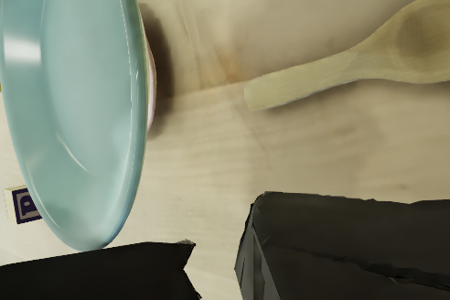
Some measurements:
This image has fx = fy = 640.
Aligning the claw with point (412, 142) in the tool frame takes 8.7 cm right and 2.8 cm down.
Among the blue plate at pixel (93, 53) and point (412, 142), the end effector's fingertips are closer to the blue plate at pixel (93, 53).
